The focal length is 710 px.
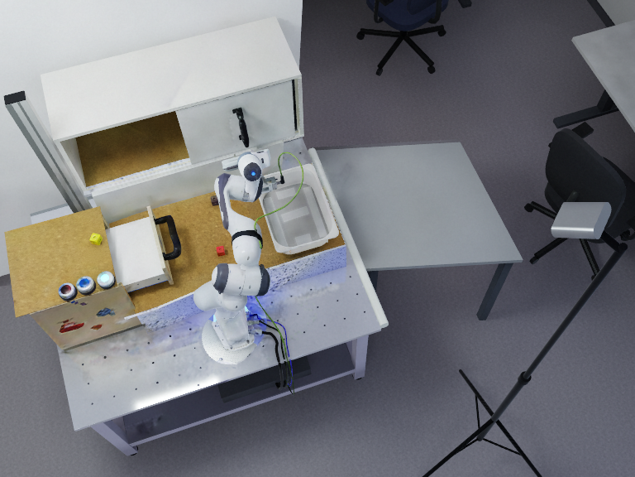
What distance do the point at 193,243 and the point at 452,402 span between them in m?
1.685

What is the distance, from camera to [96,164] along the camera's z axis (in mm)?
3151

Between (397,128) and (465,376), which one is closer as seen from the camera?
(465,376)

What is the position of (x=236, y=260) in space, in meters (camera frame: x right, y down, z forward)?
(-0.295, 0.080, 2.584)

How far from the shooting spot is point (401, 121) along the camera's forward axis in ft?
15.676

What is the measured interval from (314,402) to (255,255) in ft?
5.102

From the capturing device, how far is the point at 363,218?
11.463ft

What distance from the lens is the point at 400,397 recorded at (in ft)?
12.705

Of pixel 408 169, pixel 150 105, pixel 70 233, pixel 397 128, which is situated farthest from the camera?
pixel 397 128

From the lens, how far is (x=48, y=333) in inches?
118.31

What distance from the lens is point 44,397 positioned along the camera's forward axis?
392.5cm

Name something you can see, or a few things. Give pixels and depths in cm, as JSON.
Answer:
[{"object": "drawer", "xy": [128, 240], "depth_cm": 310.7}, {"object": "sliding cabinet door", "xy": [215, 137], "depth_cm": 304.5}]

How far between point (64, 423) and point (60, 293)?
4.415ft

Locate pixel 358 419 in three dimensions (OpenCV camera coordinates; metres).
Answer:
(0.222, 0.978, 3.820)

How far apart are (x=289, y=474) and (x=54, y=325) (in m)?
1.484

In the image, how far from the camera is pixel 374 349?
13.145 ft

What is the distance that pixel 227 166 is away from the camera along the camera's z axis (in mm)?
2874

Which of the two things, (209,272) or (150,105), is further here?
(209,272)
